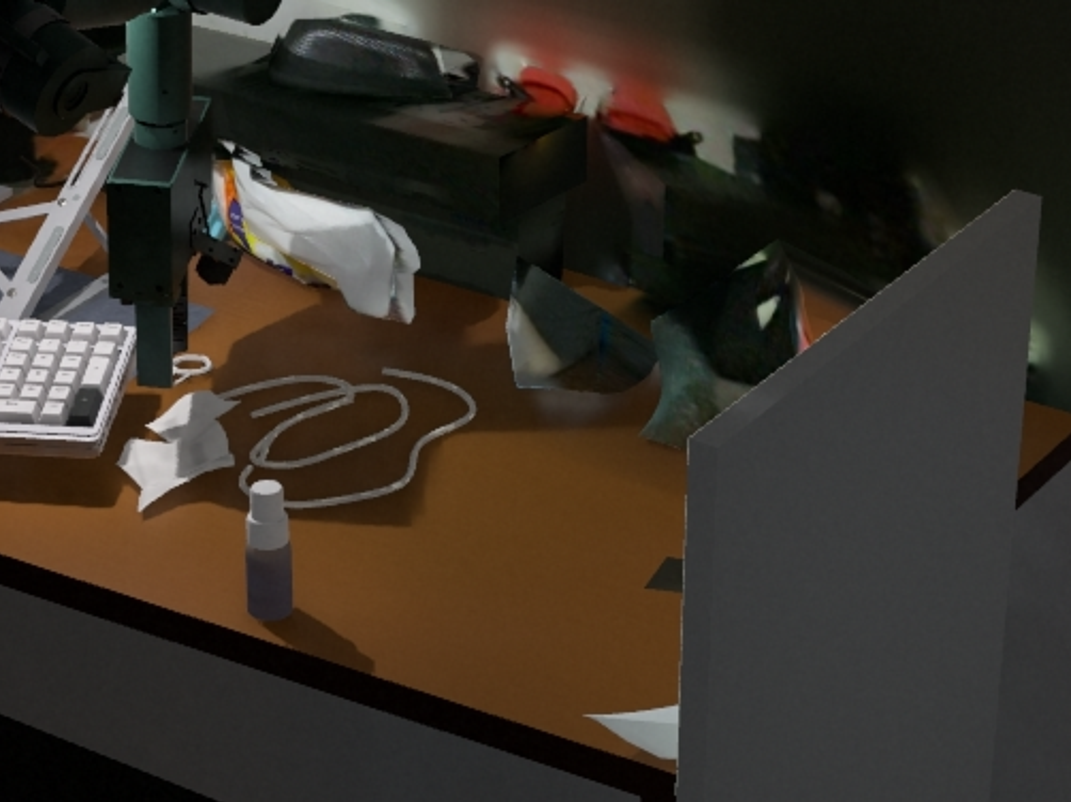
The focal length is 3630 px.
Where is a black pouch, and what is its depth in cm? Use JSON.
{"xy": [314, 52], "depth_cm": 277.8}
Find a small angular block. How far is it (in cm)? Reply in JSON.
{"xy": [577, 350], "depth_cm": 265.3}
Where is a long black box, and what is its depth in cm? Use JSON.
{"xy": [372, 148], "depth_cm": 273.4}
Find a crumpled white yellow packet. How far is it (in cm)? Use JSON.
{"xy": [385, 274], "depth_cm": 268.2}
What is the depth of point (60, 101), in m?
2.117
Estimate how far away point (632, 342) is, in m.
2.670
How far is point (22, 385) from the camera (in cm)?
252.4
